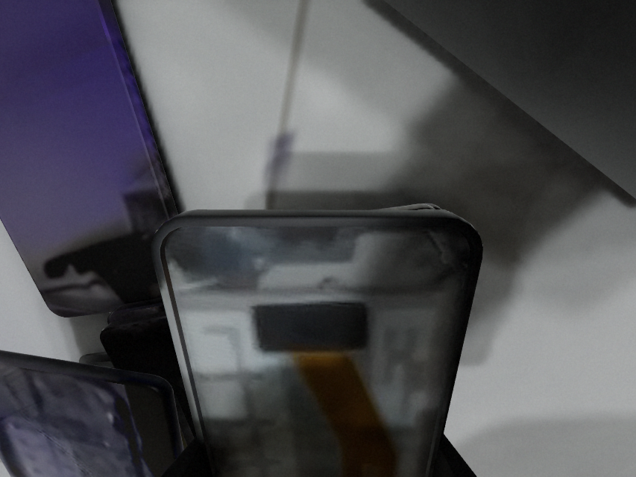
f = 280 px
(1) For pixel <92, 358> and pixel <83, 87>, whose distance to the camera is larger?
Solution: pixel <92, 358>
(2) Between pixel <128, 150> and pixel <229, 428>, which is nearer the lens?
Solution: pixel <229, 428>
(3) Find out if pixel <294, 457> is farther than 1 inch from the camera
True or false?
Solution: true
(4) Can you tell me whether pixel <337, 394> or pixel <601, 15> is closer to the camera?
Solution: pixel <601, 15>
